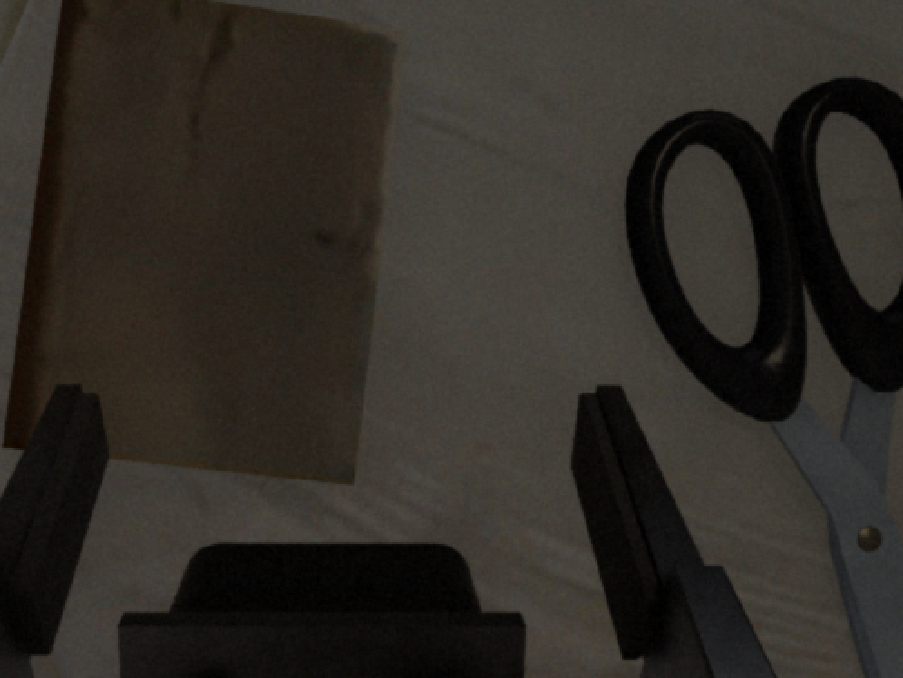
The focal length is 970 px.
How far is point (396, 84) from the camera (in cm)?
19.6
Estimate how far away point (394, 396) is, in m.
0.222
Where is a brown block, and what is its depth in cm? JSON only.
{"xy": [185, 240], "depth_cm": 19.1}
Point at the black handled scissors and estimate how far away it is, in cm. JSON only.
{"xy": [867, 575], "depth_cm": 22.4}
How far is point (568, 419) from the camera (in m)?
0.226
